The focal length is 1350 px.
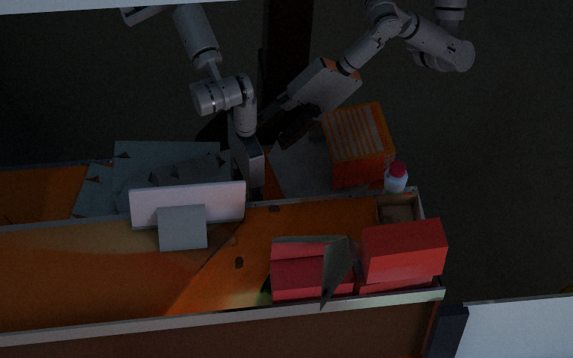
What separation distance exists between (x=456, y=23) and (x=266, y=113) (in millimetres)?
573

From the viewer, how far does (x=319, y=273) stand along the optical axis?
3036 millimetres

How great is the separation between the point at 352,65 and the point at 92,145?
1.65 meters

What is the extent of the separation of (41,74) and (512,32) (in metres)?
1.77

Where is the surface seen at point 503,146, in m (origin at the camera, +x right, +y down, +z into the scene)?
(0.771, -0.115, 4.814)

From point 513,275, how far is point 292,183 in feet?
3.97

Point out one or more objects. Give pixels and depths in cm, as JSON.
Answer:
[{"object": "box", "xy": [342, 158], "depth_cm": 351.9}, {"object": "flat sheet", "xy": [95, 202], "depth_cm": 354.8}]

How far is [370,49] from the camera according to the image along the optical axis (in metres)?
3.26

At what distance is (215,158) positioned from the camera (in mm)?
3603

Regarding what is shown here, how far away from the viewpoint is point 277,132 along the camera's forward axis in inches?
162.23

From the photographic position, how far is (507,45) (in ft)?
16.68

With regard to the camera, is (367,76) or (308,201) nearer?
(308,201)

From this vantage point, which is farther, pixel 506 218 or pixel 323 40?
pixel 323 40

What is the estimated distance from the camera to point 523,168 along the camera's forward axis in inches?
187.57

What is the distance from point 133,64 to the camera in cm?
491.7

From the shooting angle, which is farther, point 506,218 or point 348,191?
point 506,218

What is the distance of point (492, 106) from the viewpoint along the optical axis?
491.3 cm

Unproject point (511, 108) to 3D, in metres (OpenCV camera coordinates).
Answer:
(0.817, -0.256, 4.913)
